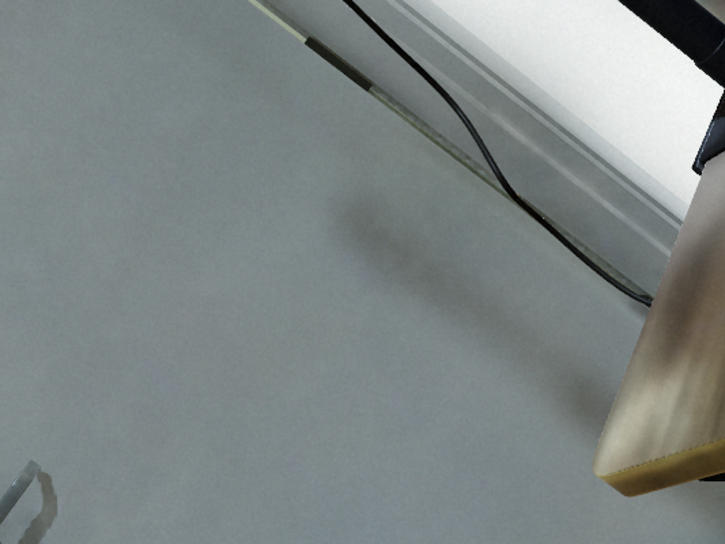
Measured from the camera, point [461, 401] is 1.57 m away.
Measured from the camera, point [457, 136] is 1.56 m away.
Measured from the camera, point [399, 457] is 1.56 m away.
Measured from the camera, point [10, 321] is 1.46 m away.
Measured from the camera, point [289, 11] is 1.52 m away.
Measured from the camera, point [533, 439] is 1.59 m away.
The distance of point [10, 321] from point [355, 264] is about 0.47 m.
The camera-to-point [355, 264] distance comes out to 1.53 m.
